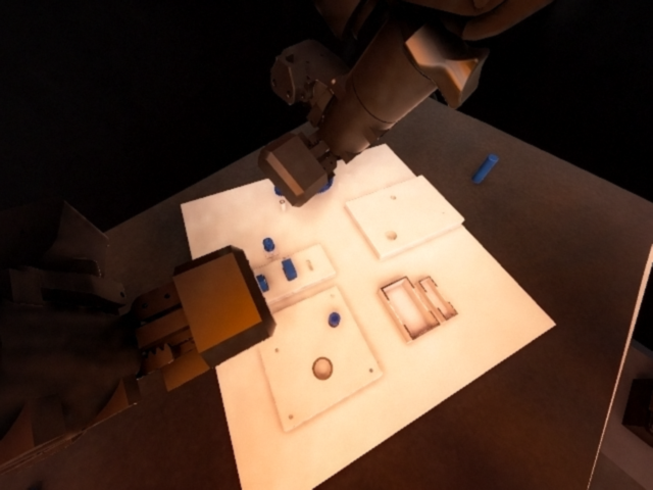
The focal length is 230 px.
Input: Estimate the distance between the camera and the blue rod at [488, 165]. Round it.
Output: 0.39 m
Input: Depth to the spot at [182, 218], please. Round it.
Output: 0.36 m
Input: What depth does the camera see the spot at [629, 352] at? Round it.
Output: 0.28 m
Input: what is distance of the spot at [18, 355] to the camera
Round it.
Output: 0.07 m
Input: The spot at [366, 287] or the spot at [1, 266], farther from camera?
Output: the spot at [366, 287]
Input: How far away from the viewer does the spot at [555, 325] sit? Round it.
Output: 0.29 m
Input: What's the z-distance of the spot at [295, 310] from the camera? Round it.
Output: 0.28 m
